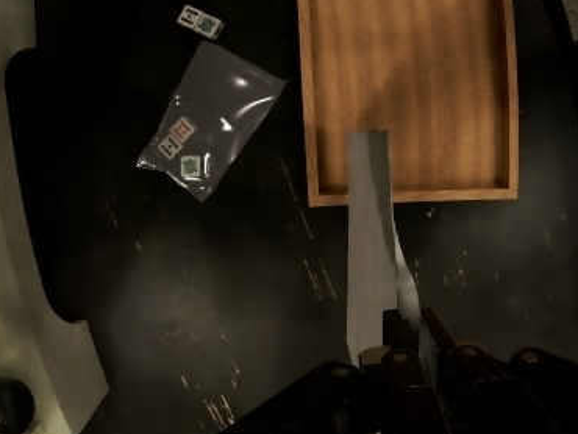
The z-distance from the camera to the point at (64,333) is 348mm.
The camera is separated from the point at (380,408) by 116mm.
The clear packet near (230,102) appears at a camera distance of 332mm.
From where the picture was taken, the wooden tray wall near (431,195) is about 329mm away.
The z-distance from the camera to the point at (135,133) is 354mm.
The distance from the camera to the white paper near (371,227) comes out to 230mm.
